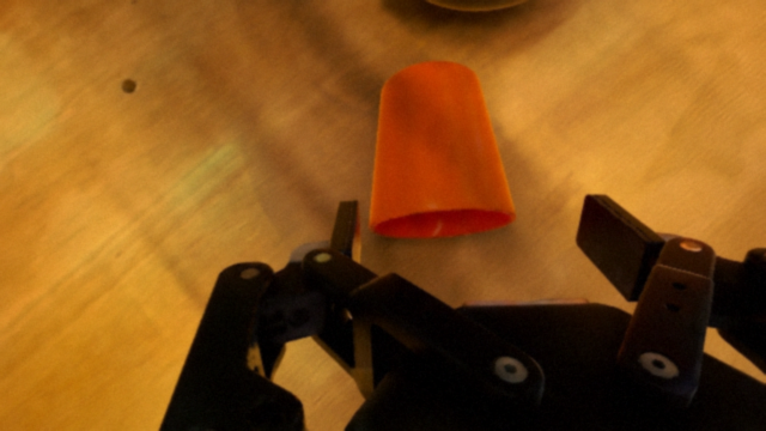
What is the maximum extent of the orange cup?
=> Roughly 10.3 centimeters.
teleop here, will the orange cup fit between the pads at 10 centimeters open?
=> yes
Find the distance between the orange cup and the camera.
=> The orange cup sits about 19.7 centimeters away.
